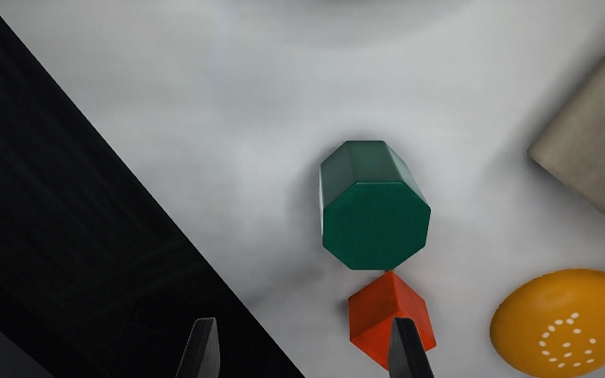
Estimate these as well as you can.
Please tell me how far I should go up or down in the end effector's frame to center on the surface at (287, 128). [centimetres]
up 5.5
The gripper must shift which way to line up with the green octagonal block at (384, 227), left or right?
right
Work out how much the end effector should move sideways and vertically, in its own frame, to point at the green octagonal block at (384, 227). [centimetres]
right 2.8 / up 3.0
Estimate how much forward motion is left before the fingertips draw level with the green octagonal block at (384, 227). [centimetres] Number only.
1.9
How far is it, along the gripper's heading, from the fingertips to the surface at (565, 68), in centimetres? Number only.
5.4
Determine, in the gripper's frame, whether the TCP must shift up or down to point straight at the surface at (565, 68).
up
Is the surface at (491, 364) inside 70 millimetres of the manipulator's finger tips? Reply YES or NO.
NO
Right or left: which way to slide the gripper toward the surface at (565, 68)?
right
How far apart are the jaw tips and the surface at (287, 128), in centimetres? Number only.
8.0
